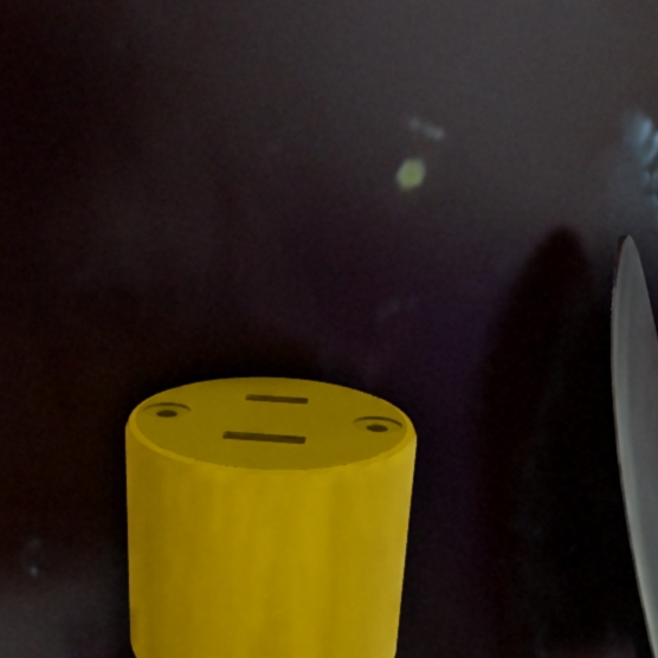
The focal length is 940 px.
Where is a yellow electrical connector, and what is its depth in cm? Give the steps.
Location: (285, 604)
Edge pixels: (128, 541), (403, 569)
Apparent span = √((403 - 128)² + (569 - 541)²) = 276 px
Physical span ≈ 2.9 cm
Distance = focal length × physical span / apparent span = 940 × 2.9 / 276 = 9.9 cm
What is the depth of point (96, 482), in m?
0.118
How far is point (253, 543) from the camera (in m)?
0.090
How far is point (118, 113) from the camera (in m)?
0.104
